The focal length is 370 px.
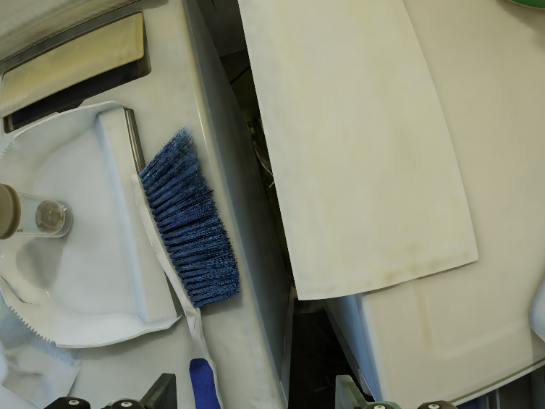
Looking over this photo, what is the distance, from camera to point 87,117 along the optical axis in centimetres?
37.2

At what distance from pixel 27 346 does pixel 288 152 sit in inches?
14.63

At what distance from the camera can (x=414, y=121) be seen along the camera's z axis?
28.2 cm

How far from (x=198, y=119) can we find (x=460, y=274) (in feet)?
0.953

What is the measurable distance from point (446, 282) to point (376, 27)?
0.726 feet

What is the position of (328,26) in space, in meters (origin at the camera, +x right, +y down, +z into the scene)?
(0.048, -0.150, 0.290)

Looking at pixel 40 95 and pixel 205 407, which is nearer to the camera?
pixel 205 407

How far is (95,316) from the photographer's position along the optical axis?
0.366m

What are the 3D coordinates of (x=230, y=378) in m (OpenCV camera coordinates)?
(-0.042, 0.176, 0.351)

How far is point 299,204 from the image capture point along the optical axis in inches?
11.31

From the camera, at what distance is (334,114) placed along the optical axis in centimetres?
28.3

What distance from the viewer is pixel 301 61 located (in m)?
0.290

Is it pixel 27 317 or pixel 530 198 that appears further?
pixel 27 317

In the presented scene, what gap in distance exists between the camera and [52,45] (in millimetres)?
401

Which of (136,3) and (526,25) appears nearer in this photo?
(526,25)

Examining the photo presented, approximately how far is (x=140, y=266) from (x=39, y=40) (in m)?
0.332

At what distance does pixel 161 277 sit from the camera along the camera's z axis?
359 millimetres
